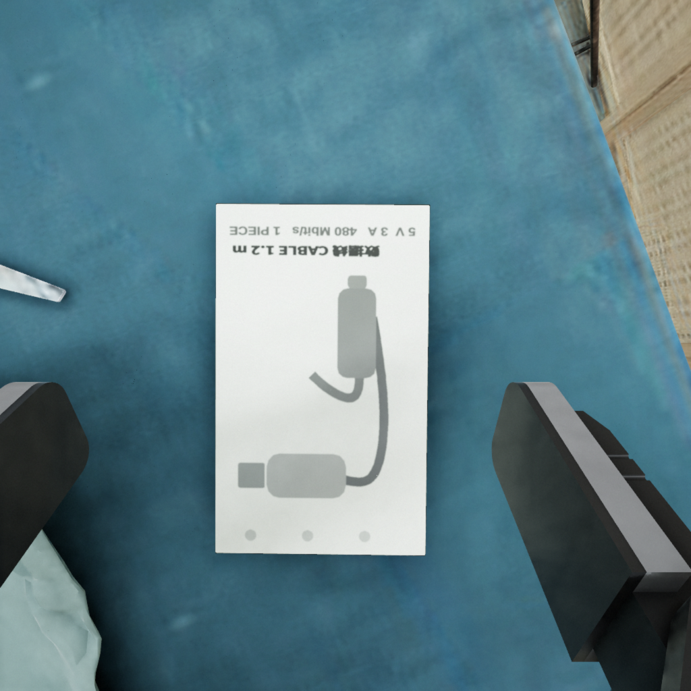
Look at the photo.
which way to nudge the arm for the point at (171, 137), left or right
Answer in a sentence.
Measured against the claw, the point at (171, 137) lies left.
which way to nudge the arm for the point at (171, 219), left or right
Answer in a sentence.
Measured against the claw, the point at (171, 219) lies left.
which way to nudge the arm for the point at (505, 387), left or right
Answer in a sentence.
Measured against the claw, the point at (505, 387) lies right.
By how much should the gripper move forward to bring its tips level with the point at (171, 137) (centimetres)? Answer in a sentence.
The gripper's remaining advance to be level with the point at (171, 137) is 10.4 centimetres.
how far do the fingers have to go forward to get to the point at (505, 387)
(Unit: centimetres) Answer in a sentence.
The along-axis distance from the fingertips to the point at (505, 387) works out to 5.5 centimetres.
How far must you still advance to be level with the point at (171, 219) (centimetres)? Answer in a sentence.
The approach-axis offset between the TCP and the point at (171, 219) is 8.8 centimetres.
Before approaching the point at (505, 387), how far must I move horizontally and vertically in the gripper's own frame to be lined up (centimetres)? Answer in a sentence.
To center the point at (505, 387) on the tool axis, the gripper moves 7.3 centimetres to the right and 3.9 centimetres down.
